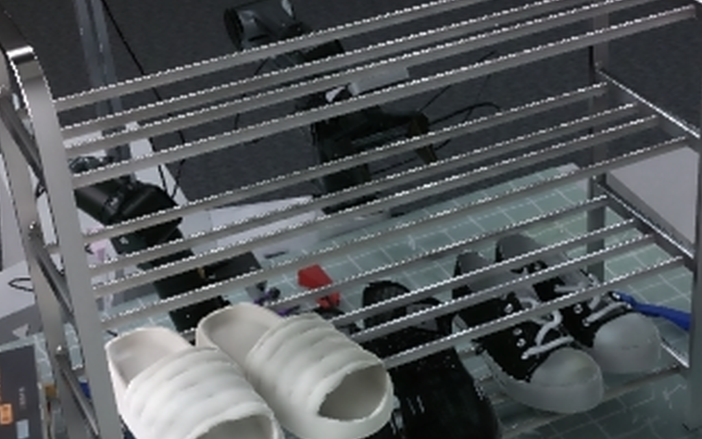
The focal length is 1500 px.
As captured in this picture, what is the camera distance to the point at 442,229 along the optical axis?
2.108 m

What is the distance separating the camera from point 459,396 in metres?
1.566

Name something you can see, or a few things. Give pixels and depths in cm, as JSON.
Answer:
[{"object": "metal shoe rack", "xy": [44, 166], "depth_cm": 121.0}, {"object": "white open-toed shoe", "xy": [187, 433], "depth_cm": 134.7}]

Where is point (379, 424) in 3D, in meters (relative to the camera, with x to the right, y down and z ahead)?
(0.026, 0.189, 1.379)

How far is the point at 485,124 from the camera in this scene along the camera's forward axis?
160.0 cm

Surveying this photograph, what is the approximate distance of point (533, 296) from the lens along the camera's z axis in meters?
1.690

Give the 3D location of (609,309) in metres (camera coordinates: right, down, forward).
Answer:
(0.289, 0.101, 1.661)

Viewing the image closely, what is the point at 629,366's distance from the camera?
162.8 centimetres

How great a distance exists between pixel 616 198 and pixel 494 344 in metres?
0.218

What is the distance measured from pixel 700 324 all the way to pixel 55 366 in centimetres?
68.0

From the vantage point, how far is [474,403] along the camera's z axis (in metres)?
1.566

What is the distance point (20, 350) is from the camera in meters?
1.749

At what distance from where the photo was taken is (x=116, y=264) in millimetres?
1420

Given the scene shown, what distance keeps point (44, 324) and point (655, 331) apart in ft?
2.132

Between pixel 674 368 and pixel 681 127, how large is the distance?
295mm
